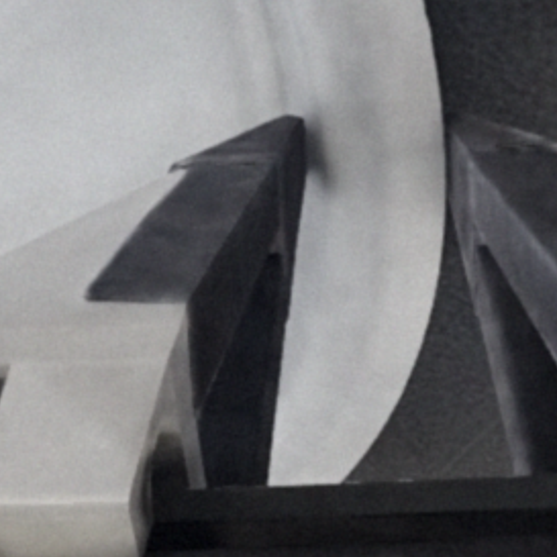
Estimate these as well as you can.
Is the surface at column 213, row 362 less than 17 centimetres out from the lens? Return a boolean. True
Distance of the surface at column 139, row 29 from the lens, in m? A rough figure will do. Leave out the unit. 0.17
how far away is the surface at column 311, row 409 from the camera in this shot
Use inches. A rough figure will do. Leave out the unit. 7
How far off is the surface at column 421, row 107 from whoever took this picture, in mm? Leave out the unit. 148
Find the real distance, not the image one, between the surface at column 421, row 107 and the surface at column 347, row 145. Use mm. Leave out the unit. 12
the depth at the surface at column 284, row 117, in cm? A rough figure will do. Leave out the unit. 16
